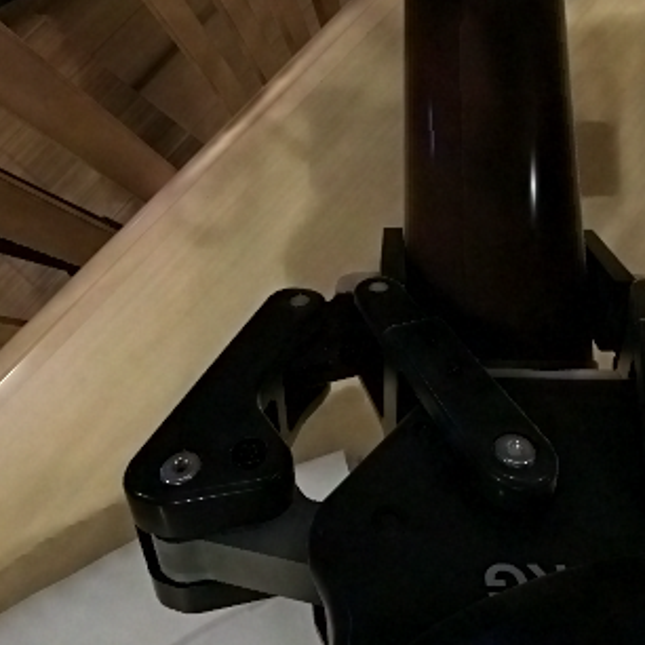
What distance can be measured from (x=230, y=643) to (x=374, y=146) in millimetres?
209

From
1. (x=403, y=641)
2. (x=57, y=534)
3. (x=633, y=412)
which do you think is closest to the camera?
(x=403, y=641)

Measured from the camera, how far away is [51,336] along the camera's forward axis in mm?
262

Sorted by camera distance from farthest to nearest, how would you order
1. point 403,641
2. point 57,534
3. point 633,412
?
point 57,534 > point 633,412 > point 403,641

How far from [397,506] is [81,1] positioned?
1424mm

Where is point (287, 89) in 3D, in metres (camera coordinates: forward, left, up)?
(0.255, 0.018, 0.124)

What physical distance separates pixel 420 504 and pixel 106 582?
0.179 metres

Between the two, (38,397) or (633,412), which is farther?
(38,397)

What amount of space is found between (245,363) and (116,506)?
7.11 inches

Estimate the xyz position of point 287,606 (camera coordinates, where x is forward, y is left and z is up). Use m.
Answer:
(0.196, 0.010, -0.094)

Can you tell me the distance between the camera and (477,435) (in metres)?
0.076

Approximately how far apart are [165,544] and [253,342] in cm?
3.7

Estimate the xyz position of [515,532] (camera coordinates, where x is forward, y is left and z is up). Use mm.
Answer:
(71, -26, -27)

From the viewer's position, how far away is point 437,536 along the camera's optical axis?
0.236ft

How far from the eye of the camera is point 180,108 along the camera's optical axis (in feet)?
3.545

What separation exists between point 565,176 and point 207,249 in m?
0.176

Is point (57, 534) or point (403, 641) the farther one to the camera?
point (57, 534)

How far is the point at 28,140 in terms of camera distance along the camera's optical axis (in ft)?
3.684

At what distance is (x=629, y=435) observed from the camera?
0.271 feet

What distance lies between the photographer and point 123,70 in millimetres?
1106

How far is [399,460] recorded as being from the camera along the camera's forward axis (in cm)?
8.3

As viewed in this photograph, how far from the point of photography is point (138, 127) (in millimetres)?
1091
